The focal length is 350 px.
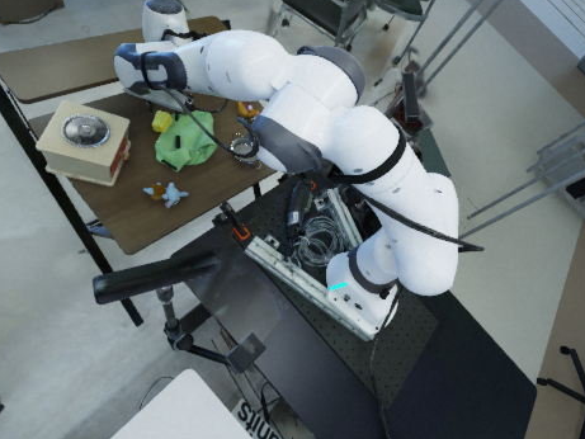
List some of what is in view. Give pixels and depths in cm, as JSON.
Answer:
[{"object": "blue brown plush toy", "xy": [171, 193], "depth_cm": 97.6}, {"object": "drawer box", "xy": [57, 150], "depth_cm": 84.8}, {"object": "steel pot lid", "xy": [81, 135], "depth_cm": 87.5}]

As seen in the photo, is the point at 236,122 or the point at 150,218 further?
the point at 236,122

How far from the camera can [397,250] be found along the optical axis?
59.0cm

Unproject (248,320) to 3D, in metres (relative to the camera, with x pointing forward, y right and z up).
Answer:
(0.866, -0.099, -0.239)

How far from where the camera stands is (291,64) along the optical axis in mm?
510

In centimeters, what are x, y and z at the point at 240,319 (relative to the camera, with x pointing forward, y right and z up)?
(86.1, -11.7, -23.5)

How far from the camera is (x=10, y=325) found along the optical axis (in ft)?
4.512

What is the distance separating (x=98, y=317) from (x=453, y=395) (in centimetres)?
130.1

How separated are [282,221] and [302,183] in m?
0.126

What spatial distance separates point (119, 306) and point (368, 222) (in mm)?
1085

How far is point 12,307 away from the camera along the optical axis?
139.7 cm

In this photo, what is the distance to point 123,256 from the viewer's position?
157.9 centimetres

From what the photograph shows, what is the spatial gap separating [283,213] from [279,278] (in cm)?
18.9

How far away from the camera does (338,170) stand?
1.837ft

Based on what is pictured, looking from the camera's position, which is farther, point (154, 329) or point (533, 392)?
point (154, 329)

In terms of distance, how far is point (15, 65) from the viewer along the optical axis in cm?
88.2

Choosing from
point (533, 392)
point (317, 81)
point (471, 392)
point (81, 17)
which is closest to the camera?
point (317, 81)

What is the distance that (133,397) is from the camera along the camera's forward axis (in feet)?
4.578
